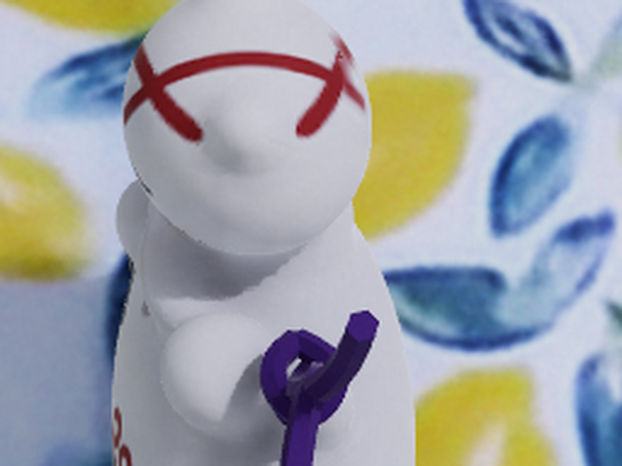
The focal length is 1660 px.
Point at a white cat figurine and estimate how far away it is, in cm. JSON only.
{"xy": [249, 246], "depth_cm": 27.1}
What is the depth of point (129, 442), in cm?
29.2
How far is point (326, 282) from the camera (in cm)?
29.2
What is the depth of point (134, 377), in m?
0.29
